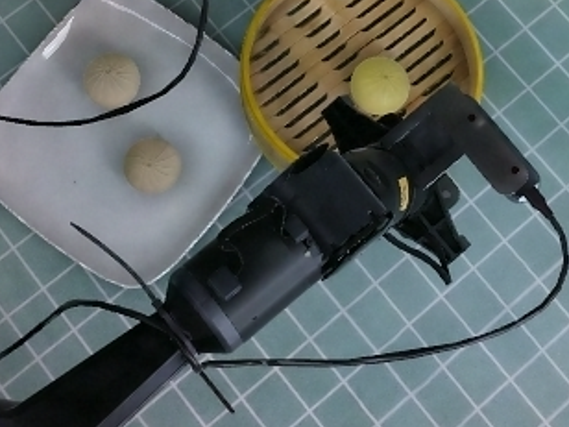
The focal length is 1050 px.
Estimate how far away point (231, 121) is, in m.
0.996
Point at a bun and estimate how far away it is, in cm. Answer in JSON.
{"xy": [159, 158], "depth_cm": 94.4}
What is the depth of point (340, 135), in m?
0.774
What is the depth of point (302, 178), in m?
0.601
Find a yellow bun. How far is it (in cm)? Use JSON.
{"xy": [385, 85], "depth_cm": 93.8}
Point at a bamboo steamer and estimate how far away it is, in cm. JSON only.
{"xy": [459, 34], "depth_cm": 100.0}
